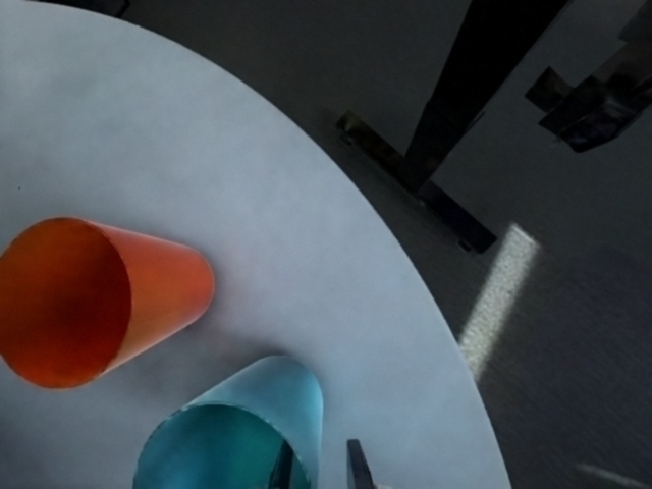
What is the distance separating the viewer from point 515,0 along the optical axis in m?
0.230

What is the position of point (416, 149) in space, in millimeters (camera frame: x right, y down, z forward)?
(193, -204, 574)

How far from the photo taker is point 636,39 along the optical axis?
14.4 centimetres

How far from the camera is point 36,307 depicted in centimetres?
14.1

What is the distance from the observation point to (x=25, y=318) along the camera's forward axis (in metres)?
0.136

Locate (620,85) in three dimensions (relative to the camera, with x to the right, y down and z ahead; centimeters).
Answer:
(15.7, -8.5, 14.3)

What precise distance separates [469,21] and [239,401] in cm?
38.1

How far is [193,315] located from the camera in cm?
17.2

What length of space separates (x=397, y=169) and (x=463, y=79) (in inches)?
18.26

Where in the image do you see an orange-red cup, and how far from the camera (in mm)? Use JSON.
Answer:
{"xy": [145, 290], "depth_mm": 122}

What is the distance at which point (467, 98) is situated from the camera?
0.358 meters

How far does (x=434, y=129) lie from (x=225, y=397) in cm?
49.8

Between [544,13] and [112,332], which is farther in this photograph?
[544,13]

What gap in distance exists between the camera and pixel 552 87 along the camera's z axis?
172 mm

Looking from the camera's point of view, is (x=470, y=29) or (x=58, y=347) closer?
(x=58, y=347)

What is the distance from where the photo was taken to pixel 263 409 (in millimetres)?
109

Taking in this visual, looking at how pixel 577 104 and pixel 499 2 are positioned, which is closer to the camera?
pixel 577 104

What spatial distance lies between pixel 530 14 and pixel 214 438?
39.9 centimetres
